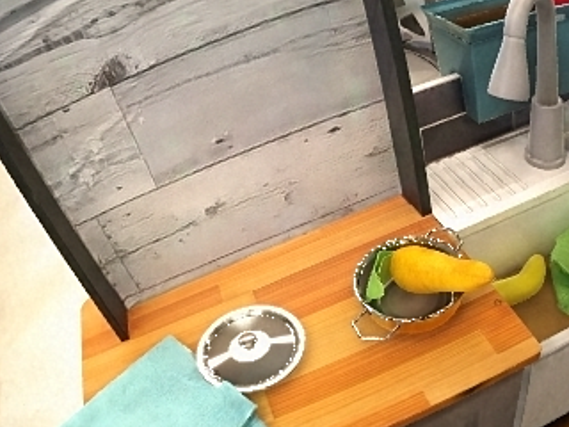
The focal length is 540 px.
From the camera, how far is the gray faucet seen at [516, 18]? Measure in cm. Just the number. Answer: 41.3
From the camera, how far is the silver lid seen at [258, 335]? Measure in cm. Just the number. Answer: 47.0
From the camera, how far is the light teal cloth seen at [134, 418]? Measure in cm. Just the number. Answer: 42.4
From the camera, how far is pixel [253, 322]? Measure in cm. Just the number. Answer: 48.6
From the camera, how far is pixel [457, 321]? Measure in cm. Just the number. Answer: 43.4
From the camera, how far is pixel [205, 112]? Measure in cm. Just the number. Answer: 47.5
